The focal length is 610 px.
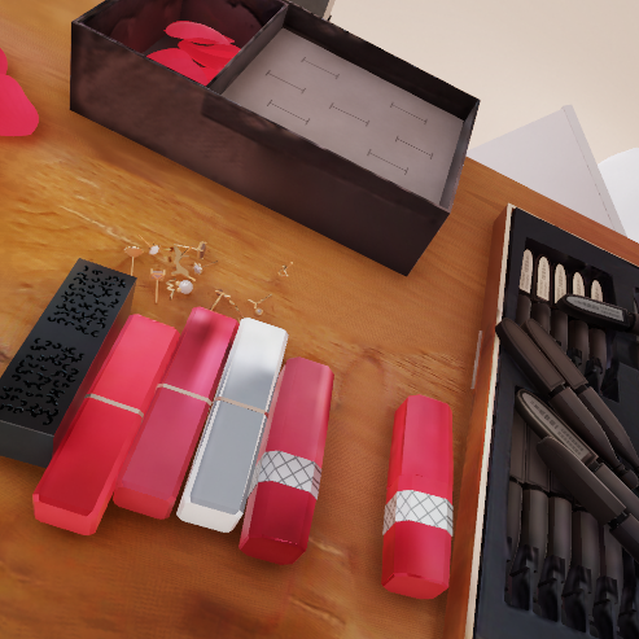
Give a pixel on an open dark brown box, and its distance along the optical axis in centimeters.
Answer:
[245,162], 29.9 centimeters

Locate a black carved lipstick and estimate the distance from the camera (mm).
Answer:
(78, 307), 217 mm

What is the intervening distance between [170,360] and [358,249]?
131 mm

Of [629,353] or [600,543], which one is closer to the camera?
[600,543]

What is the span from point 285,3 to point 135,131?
12.6cm

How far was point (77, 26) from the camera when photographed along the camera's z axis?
0.27 m

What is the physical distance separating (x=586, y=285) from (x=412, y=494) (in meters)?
0.20

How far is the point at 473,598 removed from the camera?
0.21 m

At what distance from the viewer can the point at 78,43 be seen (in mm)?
280

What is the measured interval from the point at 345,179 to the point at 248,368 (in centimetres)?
11.0

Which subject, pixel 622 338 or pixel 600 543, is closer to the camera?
pixel 600 543

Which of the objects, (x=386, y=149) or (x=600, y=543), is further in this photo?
(x=386, y=149)

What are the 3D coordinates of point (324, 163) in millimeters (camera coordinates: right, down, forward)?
(3, -73, 285)

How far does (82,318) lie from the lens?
21.6 cm

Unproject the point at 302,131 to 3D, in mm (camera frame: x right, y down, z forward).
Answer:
(-9, -96, 309)

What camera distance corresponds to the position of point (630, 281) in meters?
0.35

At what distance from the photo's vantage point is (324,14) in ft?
2.34

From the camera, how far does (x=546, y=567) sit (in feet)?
0.76

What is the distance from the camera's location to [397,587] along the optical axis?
21.3 centimetres
